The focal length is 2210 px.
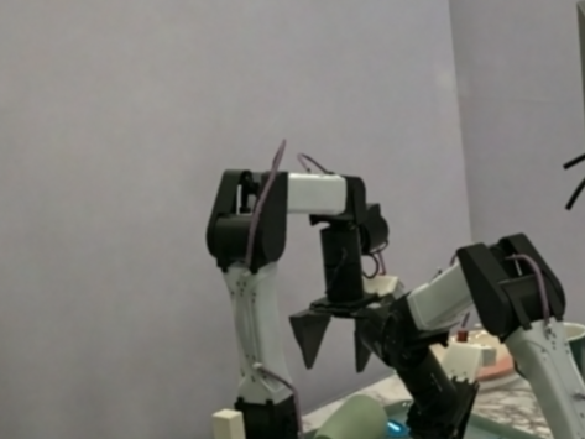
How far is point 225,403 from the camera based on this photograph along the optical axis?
133.69 inches

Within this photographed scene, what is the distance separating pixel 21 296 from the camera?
10.189 feet

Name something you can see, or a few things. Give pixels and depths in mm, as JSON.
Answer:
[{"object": "light green cup", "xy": [355, 426], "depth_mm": 3187}]

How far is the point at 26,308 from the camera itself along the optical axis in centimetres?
311.3

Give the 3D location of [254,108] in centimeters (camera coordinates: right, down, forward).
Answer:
(-5.9, -17.0, 339.5)

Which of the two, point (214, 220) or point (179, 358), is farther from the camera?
point (179, 358)

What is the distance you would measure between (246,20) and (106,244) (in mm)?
424

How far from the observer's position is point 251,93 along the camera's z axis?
133.44 inches

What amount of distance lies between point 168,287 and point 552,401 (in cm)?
82.4

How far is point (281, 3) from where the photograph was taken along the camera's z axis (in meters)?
3.418

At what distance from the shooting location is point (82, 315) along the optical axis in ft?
10.443

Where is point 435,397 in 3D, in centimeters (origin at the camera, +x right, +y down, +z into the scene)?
(19.2, 23.8, 295.1)

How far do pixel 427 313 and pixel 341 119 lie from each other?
732 millimetres

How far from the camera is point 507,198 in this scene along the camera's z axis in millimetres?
3697

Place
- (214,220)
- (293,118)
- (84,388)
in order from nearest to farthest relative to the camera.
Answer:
(214,220), (84,388), (293,118)

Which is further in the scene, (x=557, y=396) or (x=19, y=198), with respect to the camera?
(x=19, y=198)

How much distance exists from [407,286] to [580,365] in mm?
447

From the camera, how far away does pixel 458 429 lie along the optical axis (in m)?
3.042
